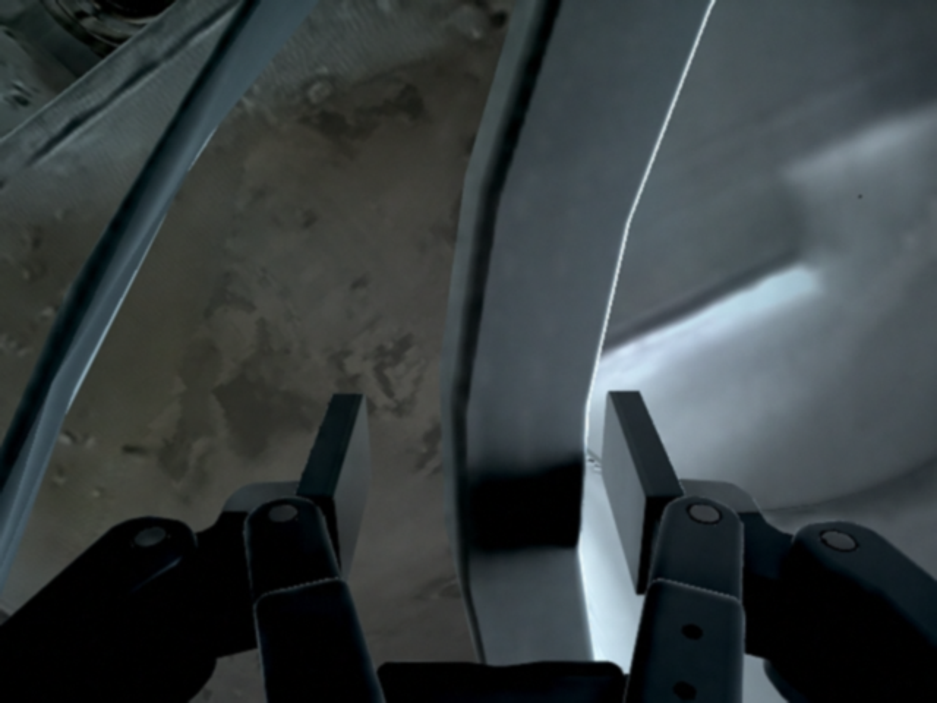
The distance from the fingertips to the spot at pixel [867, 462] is 14 inches.
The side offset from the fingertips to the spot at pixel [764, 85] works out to 5 inches to the right.
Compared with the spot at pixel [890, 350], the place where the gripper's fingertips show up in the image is lower.
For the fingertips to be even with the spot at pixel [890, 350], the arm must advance 9 inches.
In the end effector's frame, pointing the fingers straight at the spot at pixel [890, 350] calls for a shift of 9 inches to the right and 3 inches down.
